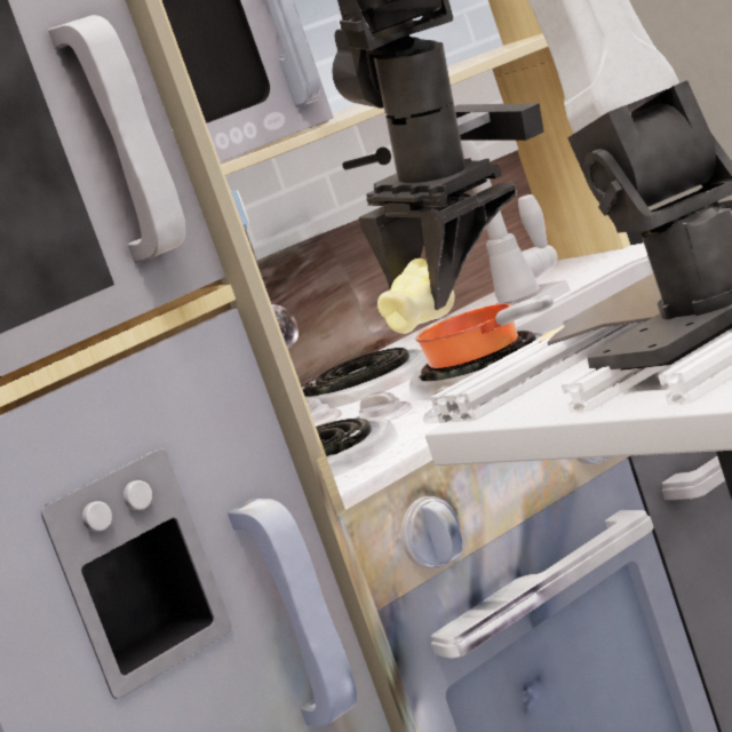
**Question:** So is the yellow bell pepper at column 396, row 307 further from the camera than 3 m, would you say? True or false?
**Answer:** False

**Question:** How far off is the stove knob at column 389, row 400 from whoever took this picture?
**Answer:** 1.58 m

**Question:** please estimate depth for point column 682, row 311
**Answer:** 1.26 m

**Question:** does point column 134, row 506 sit closer to the lens than point column 231, row 102 does
True or false?
**Answer:** True

**Question:** Distance, the yellow bell pepper at column 396, row 307 to the stove knob at column 389, row 400?
**Answer:** 0.09 m

**Question:** camera to point column 681, row 142 distance pls
**Answer:** 1.25 m

**Question:** Give me the depth of the orange pot at column 495, row 329.
**Answer:** 1.60 m

